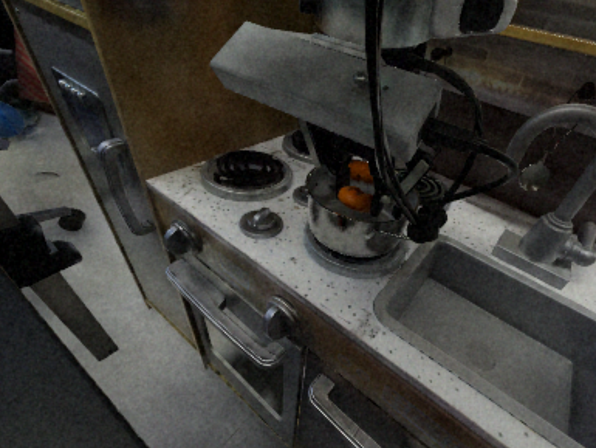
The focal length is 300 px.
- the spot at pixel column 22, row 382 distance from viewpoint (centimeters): 11.5
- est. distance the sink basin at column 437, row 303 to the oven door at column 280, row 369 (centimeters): 26.8
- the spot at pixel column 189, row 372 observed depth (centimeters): 81.6
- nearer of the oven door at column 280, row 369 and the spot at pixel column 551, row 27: spot at pixel column 551, row 27
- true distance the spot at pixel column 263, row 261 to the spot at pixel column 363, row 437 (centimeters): 22.7
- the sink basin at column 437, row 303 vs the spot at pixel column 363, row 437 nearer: spot at pixel column 363, row 437
